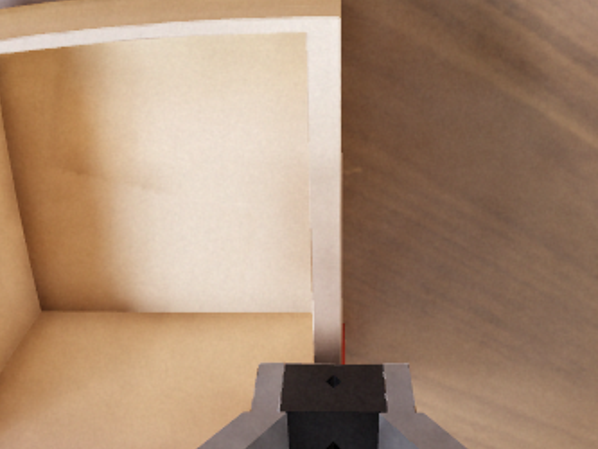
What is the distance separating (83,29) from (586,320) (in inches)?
7.60

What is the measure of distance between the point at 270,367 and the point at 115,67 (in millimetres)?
116

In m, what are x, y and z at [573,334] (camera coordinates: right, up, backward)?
(0.098, -0.039, -0.231)

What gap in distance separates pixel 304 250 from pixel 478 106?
0.233 ft

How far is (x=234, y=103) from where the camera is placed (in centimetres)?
20.3

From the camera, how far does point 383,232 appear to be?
8.65 inches

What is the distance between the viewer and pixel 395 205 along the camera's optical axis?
216 millimetres

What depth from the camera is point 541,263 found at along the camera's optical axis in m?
0.221

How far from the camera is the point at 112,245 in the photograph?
0.736ft

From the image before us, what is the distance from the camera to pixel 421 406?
0.810ft

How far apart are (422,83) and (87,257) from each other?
0.123 meters

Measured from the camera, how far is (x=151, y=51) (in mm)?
198

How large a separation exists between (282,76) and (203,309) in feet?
0.276

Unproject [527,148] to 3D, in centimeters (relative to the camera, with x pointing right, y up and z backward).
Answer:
(7.0, 2.4, -20.5)

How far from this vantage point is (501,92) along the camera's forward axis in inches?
7.83

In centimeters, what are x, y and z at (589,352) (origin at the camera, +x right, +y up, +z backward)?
(10.6, -4.6, -23.4)

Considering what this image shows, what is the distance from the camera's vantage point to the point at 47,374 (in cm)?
20.1

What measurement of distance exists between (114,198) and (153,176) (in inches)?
0.62
